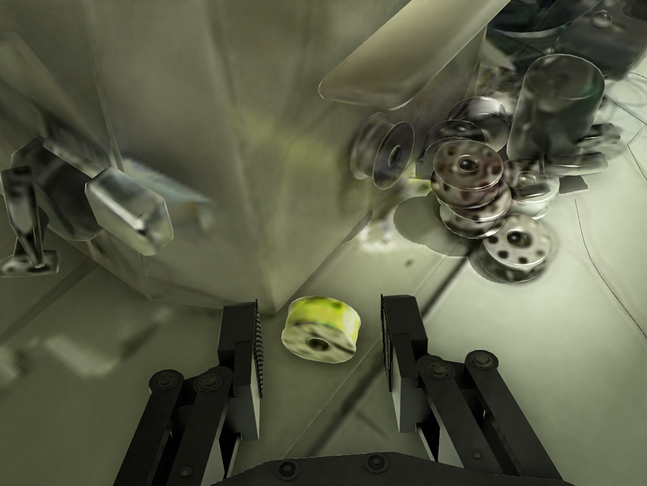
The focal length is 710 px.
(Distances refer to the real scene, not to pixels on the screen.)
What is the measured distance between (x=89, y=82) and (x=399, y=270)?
0.12 m

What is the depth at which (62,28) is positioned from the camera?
0.12 meters

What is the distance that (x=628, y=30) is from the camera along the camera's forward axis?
28.2 cm

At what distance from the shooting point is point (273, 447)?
0.18 metres

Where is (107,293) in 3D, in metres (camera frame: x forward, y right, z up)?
(0.214, -0.066, -0.015)

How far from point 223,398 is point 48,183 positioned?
0.214 ft

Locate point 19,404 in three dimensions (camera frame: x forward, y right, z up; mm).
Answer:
(193, -83, -44)

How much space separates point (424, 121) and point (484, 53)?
0.07m

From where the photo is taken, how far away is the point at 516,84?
27.2 cm

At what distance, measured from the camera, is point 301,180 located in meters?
0.19

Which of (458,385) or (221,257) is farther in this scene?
(221,257)

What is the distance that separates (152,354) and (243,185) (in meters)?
0.06

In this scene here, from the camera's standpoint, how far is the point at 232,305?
0.18m

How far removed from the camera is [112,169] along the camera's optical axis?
15.4 cm

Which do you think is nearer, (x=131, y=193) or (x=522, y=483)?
(x=522, y=483)

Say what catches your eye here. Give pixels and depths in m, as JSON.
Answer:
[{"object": "bobbin", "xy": [328, 328], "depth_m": 0.184}, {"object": "reverse lever", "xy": [374, 64], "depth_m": 0.151}]

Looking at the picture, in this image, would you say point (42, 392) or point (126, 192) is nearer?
point (126, 192)

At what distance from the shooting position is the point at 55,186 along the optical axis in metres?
0.17
